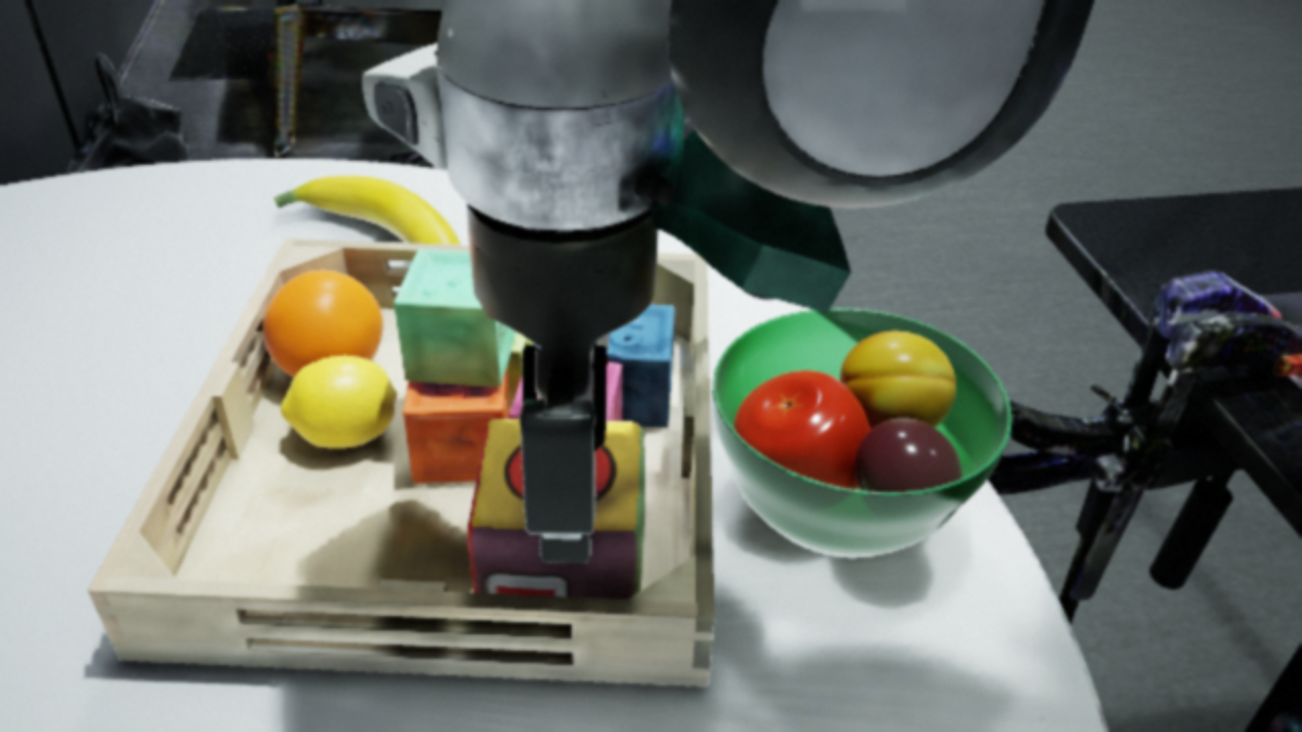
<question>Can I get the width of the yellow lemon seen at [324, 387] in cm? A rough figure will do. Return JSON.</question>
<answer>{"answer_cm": 6}</answer>
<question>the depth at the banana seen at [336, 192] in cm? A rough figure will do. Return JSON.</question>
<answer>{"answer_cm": 82}</answer>
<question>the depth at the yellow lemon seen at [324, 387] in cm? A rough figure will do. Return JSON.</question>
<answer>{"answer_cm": 60}</answer>
